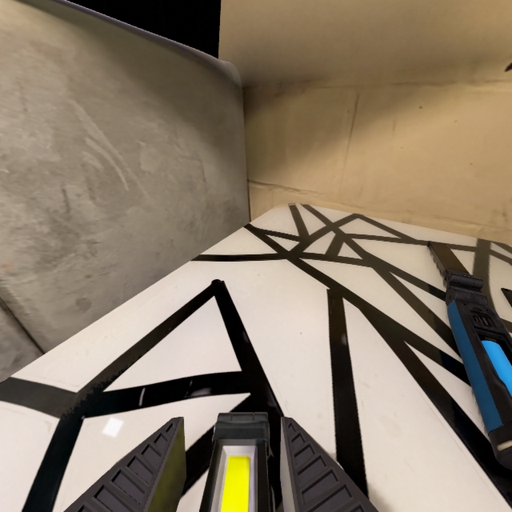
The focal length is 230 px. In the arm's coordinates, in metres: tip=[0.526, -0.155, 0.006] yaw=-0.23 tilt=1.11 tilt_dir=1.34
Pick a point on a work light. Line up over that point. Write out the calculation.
Work light: pixel (462, 288)
Spot straight below the gripper: (235, 460)
Offset right in the image ≈ 0.237 m
Offset up in the image ≈ 0.153 m
Image right, in the arm's axes = (cos(yaw), sin(yaw)) = (cos(-0.23), sin(-0.23)) = (0.974, -0.228)
Image up, in the arm's axes = (-sin(yaw), cos(yaw)) = (0.228, 0.974)
Move = offset right × image right + offset up × image up = 0.237 × (0.974, -0.228) + 0.153 × (0.228, 0.974) = (0.266, 0.095) m
New position = tip + move = (0.526, -0.155) + (0.266, 0.095) = (0.792, -0.060) m
Length of the move = √(0.266² + 0.095²) = 0.282 m
Lined up before moving (within 0.02 m)? 0.282 ≥ 0.02, so no
